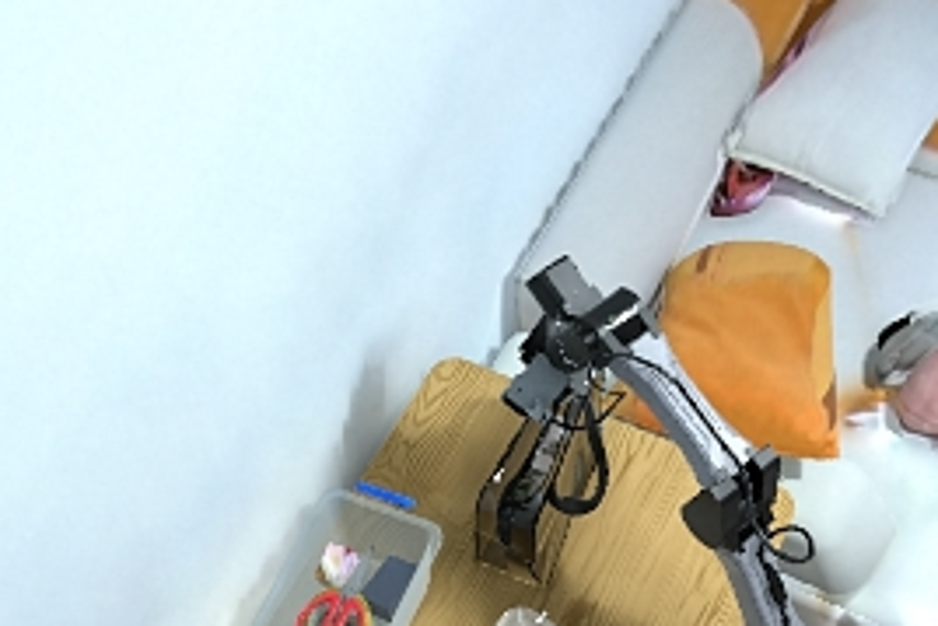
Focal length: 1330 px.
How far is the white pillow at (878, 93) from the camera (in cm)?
261.0
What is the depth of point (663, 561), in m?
1.897
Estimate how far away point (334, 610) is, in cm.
177.6
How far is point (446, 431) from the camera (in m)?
2.053
